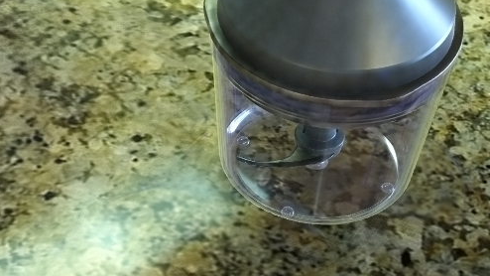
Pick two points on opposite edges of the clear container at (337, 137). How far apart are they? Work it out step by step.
True span ≈ 11.2 cm
Edge pixels: (217, 123), (422, 148)
Apparent span = √((422 - 217)² + (148 - 123)²) = 207 px
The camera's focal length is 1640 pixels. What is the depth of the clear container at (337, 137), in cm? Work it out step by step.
Distance = focal length · true span / apparent span = 1640 · 11.2 / 207 = 88.7 cm
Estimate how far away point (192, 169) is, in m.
0.94
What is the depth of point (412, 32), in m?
0.83
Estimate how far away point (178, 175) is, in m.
0.94
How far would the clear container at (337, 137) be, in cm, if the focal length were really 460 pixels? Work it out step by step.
Distance = focal length · true span / apparent span = 460 · 11.2 / 207 = 24.9 cm
